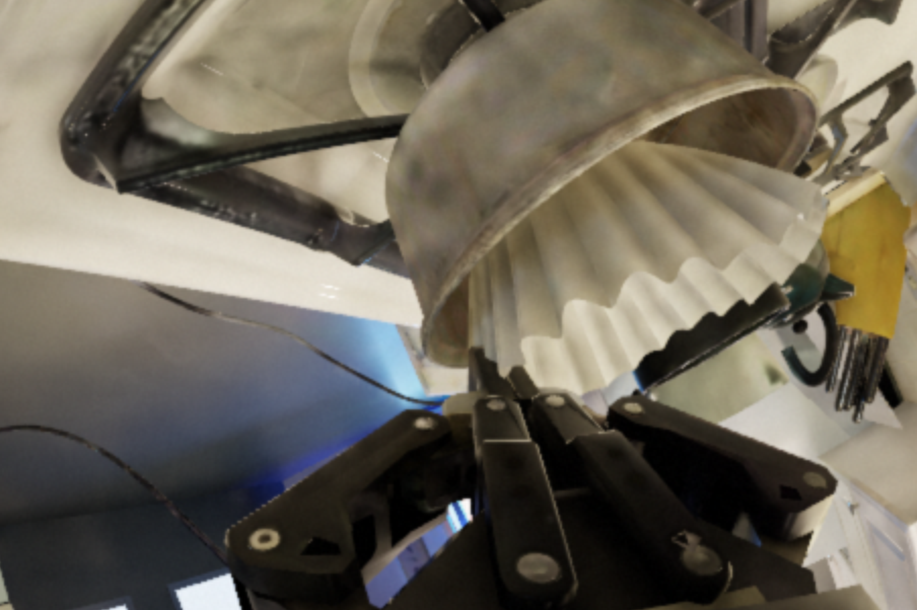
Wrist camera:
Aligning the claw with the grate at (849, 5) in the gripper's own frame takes 193 mm to the right and 167 mm up.
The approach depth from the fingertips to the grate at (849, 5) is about 51 mm.
